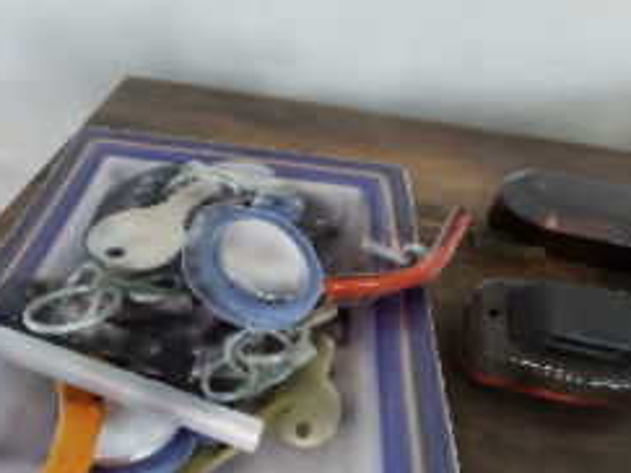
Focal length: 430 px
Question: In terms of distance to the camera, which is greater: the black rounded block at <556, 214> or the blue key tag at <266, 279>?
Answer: The more distant is the black rounded block.

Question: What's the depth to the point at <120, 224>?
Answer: Roughly 4.4 in from the viewpoint.

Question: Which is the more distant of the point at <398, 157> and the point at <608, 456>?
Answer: The point at <398, 157> is further away.

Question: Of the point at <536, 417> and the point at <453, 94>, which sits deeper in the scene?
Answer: The point at <453, 94> is further away.

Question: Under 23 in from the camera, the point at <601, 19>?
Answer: Yes.

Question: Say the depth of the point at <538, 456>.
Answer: About 5.5 in from the camera.

